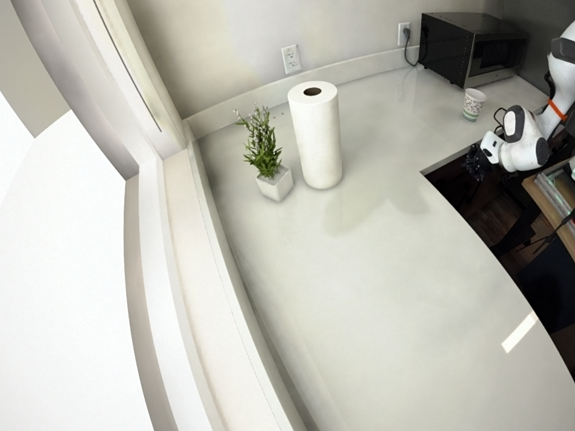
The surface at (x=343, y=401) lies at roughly 429 millimetres from the camera.
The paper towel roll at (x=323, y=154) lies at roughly 635 millimetres from the camera.
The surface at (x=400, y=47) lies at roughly 1036 millimetres from the camera.
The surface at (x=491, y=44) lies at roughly 742 millimetres from the camera.
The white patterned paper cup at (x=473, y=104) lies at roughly 738 millimetres from the camera.
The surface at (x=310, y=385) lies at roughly 460 millimetres from the camera.
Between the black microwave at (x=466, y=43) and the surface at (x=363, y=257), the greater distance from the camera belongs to the black microwave at (x=466, y=43).
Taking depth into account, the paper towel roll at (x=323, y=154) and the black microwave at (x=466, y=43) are 853 millimetres apart.
